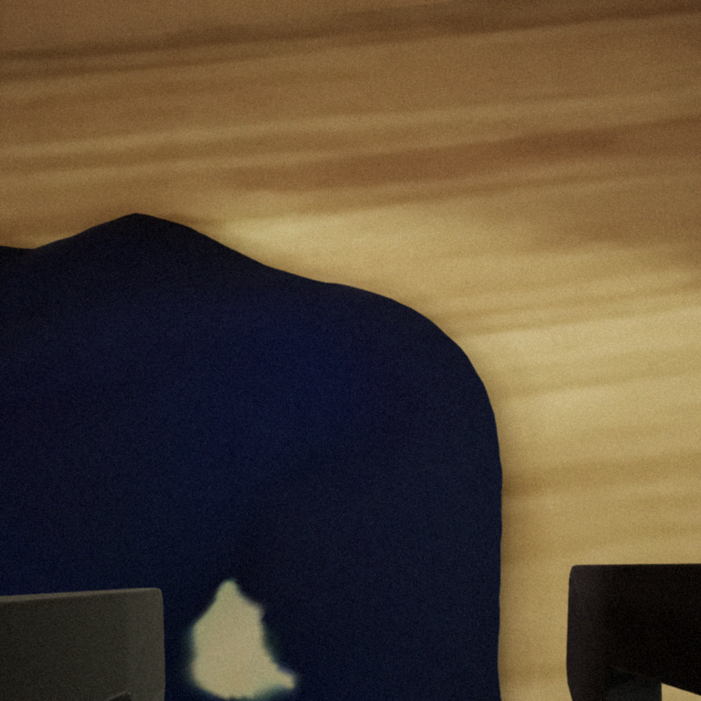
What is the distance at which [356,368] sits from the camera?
0.761 feet

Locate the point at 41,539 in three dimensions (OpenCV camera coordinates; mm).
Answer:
(-72, 44, 195)

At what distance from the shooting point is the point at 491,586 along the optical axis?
0.191 metres

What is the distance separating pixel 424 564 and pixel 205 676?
52 millimetres

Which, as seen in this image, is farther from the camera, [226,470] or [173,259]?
[173,259]

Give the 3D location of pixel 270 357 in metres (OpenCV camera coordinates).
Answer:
(-0.022, 0.002, 0.236)

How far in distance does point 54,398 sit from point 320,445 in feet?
0.246

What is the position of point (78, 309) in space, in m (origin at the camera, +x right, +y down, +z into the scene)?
(-0.080, -0.012, 0.247)

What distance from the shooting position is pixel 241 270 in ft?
0.863

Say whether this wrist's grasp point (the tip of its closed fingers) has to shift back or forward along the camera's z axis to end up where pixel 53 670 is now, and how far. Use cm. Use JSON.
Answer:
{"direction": "back", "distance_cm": 3.4}

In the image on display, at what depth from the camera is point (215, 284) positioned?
0.254 m

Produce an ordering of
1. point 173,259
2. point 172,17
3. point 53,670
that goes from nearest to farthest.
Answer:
point 53,670 < point 173,259 < point 172,17

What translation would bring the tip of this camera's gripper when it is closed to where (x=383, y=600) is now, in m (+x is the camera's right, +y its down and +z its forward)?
(0.005, 0.020, 0.082)

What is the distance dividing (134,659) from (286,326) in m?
0.162

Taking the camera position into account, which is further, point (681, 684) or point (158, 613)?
point (158, 613)

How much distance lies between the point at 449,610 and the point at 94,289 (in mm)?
142

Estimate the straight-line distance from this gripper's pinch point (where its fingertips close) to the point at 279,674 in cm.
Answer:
8.2

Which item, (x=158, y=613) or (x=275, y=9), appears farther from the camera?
(x=275, y=9)

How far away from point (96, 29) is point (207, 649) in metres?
0.311

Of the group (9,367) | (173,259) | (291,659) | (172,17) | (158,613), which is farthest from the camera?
(172,17)

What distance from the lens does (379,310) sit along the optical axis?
24.6 centimetres

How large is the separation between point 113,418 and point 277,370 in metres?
0.045

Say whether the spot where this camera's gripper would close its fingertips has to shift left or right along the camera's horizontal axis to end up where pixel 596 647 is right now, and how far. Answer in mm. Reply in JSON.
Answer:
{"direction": "right", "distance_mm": 24}

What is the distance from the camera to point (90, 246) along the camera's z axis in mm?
270

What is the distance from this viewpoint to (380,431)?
0.709ft

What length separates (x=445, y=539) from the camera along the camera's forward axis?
0.194 metres

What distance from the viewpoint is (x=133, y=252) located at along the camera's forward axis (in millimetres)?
268
